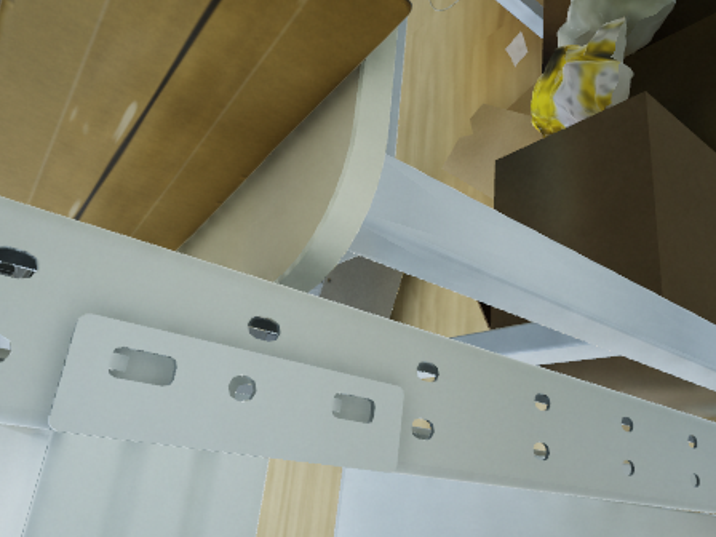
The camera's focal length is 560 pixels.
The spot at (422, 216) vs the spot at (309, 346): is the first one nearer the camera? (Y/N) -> N
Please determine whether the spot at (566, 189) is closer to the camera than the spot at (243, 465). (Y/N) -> N
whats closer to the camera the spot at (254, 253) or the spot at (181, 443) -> The spot at (181, 443) sits closer.
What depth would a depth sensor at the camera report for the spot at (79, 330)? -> Approximately 12.1 centimetres.
